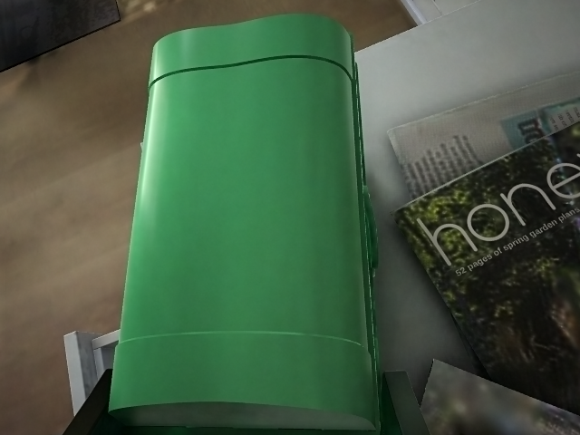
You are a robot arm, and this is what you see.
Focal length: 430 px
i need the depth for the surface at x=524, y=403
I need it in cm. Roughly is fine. 17 centimeters
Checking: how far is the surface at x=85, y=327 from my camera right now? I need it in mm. 884 millimeters
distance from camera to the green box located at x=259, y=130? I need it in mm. 128 millimeters
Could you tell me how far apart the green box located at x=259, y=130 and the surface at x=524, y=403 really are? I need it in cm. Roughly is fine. 14 centimeters
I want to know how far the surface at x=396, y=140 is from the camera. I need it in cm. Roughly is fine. 22 centimeters
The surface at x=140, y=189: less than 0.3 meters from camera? Yep
